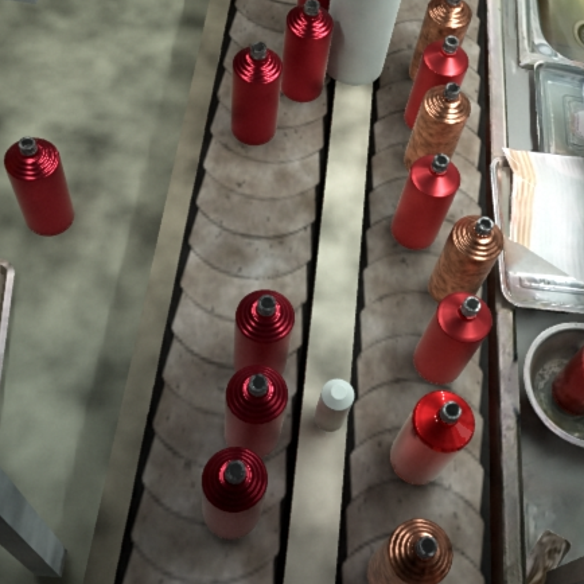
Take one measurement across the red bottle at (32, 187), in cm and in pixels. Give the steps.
Real size ~ 7.9 cm
Edges: (14, 194), (65, 177)
Size in pixels = sqrt((65 - 14)**2 + (194 - 177)**2) = 54 px
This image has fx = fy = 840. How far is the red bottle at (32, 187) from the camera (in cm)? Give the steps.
Depth = focal length * real size / size in pixels = 840 * 7.9 / 54 = 122.9 cm
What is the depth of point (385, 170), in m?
1.47
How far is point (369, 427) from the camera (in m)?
1.23
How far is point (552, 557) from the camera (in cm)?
121.6
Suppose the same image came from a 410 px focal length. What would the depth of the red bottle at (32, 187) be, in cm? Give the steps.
Depth = focal length * real size / size in pixels = 410 * 7.9 / 54 = 60.0 cm
